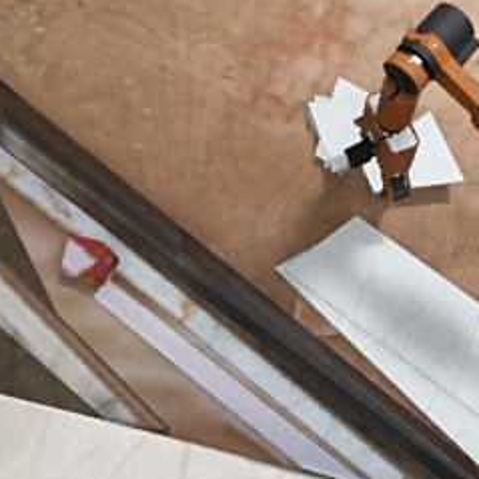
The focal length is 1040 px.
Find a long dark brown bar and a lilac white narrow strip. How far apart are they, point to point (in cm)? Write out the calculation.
Long dark brown bar: pixel (33, 127), depth ≈ 142.6 cm
Lilac white narrow strip: pixel (159, 331), depth ≈ 135.5 cm
Offset across the image ≈ 32.4 cm
Depth offset = 142.6 − 135.5 = 7.1 cm
Distance = √(offset across the image² + depth offset²) = √(32.4² + 7.1²) = 33.2 cm
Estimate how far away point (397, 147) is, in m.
1.23
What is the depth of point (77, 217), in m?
1.41
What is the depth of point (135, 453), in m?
1.28
